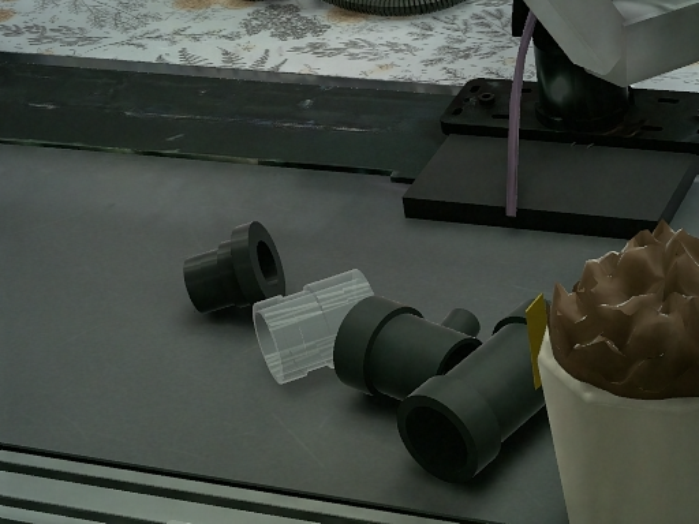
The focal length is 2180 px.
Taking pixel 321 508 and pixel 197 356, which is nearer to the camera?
pixel 321 508

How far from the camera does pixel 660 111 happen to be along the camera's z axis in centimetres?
152.3

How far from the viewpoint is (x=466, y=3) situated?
1.769 metres

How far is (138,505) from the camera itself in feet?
4.144

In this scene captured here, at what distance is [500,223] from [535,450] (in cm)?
25.5

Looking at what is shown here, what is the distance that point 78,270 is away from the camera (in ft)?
4.912

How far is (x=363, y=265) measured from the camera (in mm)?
1450

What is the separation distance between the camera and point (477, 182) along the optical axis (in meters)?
1.491

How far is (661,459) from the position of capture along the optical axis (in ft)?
3.572

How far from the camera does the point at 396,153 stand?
156.7 centimetres

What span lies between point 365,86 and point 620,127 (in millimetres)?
249

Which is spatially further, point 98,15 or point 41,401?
point 98,15

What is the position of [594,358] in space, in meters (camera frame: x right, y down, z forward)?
(0.122, 0.048, 1.085)

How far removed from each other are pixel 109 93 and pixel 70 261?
251 millimetres

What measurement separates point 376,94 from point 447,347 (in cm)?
43.8

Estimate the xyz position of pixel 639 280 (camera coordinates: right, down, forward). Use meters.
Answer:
(0.148, 0.009, 1.117)

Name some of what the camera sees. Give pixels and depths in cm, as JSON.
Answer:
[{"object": "grey pipe tee", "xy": [452, 411], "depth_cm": 120.0}, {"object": "black pipe socket", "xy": [250, 262], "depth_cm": 138.0}]

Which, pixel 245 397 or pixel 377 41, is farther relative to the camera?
pixel 377 41
